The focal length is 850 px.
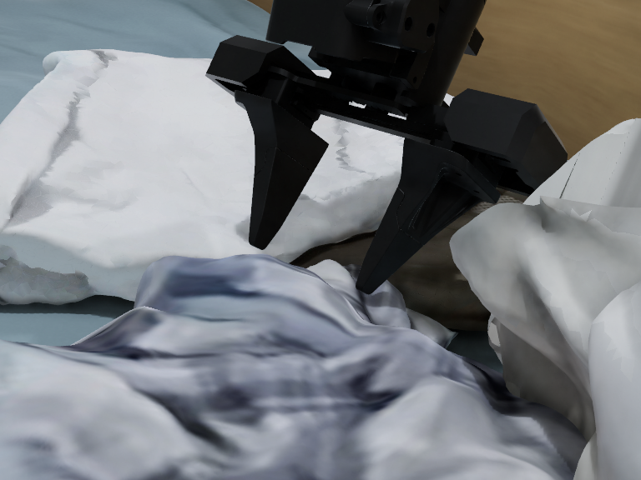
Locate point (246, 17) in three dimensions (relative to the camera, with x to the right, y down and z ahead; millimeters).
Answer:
(-88, -266, 1015)

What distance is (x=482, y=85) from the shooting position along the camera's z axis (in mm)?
774

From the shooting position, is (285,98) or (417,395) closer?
(417,395)

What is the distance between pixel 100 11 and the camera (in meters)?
1.03

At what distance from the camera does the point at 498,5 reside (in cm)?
72.7

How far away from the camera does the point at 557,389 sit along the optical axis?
0.923ft

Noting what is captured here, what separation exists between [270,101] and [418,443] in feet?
0.73

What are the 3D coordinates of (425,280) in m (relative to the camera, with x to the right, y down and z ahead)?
(0.058, 0.023, 0.473)

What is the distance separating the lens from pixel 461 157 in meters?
0.36

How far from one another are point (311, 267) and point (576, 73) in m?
0.37

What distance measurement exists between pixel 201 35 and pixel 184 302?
64.3cm

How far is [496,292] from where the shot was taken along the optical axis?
259 millimetres

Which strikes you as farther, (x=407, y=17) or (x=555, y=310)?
(x=407, y=17)

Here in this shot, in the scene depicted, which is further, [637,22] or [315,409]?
[637,22]

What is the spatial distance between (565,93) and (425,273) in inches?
11.61

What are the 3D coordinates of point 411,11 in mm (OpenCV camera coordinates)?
(37, -93, 344)

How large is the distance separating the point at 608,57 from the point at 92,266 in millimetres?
420

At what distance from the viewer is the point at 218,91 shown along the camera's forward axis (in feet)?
2.11

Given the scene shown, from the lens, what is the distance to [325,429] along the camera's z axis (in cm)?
25.5

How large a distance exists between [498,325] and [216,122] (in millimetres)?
343

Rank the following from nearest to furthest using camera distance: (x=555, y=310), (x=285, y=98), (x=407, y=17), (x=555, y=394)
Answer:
(x=555, y=310) < (x=555, y=394) < (x=407, y=17) < (x=285, y=98)

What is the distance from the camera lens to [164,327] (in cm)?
29.6

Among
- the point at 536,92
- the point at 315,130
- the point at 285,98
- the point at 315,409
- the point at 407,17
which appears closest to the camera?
the point at 315,409
